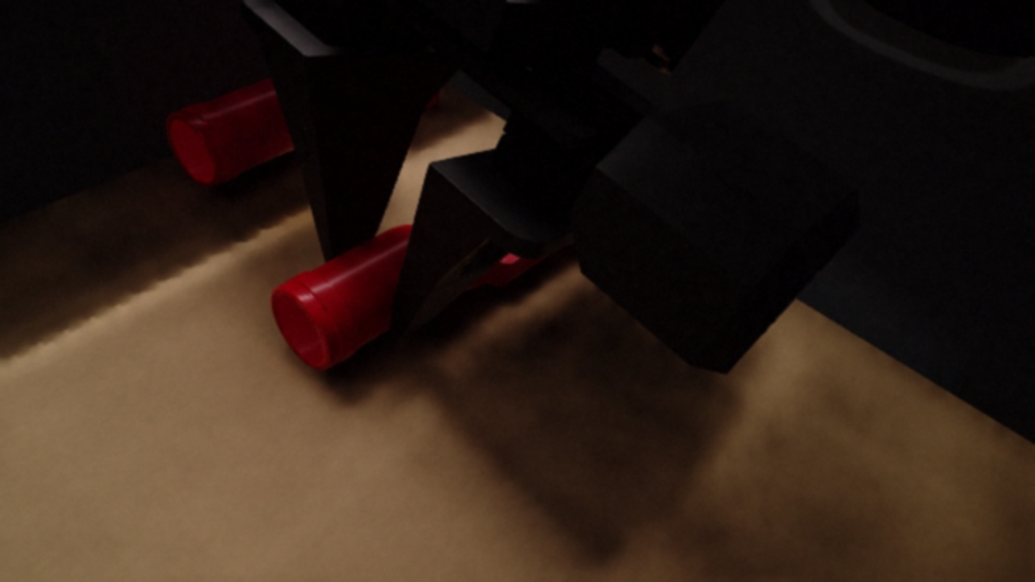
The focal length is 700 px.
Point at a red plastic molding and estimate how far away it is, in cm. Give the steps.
Location: (311, 311)
Edges: (336, 258), (375, 337)
Size in pixels = sqrt((375 - 336)**2 + (337 - 258)**2) = 88 px
Physical size ~ 2.5 cm
Depth = focal length * physical size / size in pixels = 700 * 2.5 / 88 = 19.9 cm
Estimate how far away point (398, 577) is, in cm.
16.4
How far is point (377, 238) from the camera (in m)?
0.206
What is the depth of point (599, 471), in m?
0.194
